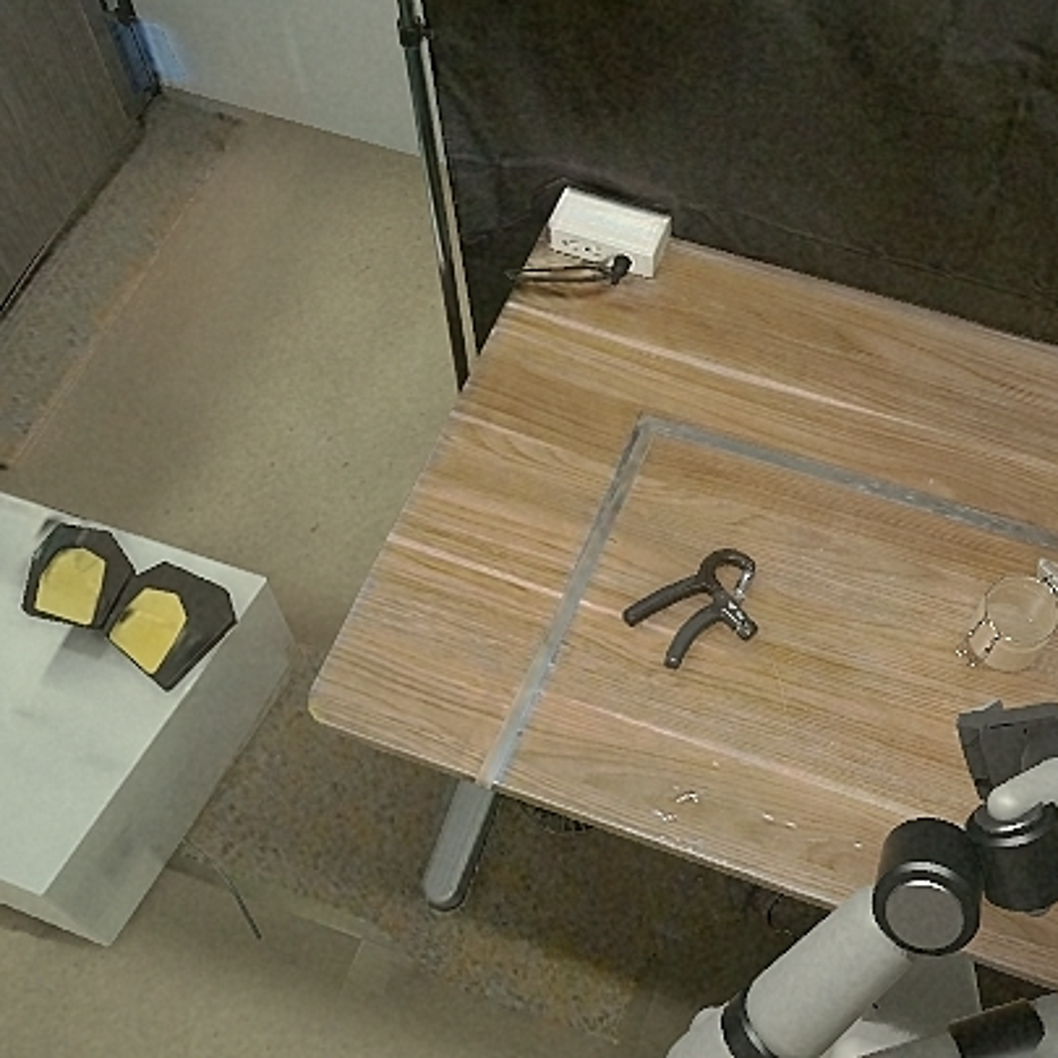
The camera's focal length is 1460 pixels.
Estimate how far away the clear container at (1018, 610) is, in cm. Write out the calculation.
Physical span ≈ 8.5 cm
Opposite edges: (995, 582), (1046, 645)
Span in the image = √((1046 - 995)² + (645 - 582)²) = 81 px
Depth = focal length · physical span / span in the image = 1460 · 8.5 / 81 = 153.2 cm
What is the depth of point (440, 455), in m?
1.68
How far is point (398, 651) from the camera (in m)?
1.55
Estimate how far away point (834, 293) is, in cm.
180.7
